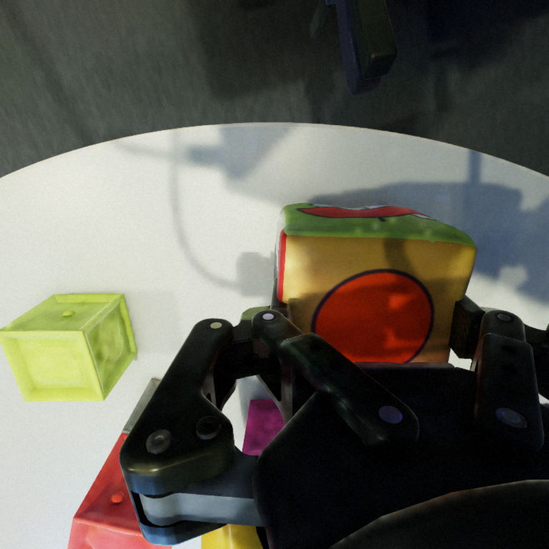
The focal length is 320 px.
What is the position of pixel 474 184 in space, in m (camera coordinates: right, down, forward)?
(0.125, -0.056, 0.200)

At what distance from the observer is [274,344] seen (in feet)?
0.335

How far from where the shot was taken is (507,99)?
81.9cm

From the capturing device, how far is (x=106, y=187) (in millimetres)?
209

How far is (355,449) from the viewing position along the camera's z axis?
6.9cm

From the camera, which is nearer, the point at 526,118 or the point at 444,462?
the point at 444,462

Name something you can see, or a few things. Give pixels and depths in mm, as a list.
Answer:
- lime green block (60,358): 199 mm

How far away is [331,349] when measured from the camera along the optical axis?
90 millimetres

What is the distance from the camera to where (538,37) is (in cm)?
76.9

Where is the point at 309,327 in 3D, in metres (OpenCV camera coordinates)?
(0.015, 0.022, 0.134)

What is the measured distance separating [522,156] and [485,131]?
129 millimetres

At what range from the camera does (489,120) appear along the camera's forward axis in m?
0.838

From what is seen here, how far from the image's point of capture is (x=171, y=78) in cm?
83.0

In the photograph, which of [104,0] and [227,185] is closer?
[227,185]

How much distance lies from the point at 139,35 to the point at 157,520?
1.025 metres

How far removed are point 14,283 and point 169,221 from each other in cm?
13.1

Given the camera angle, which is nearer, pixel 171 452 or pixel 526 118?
pixel 171 452

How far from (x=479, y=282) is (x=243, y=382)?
0.632 feet
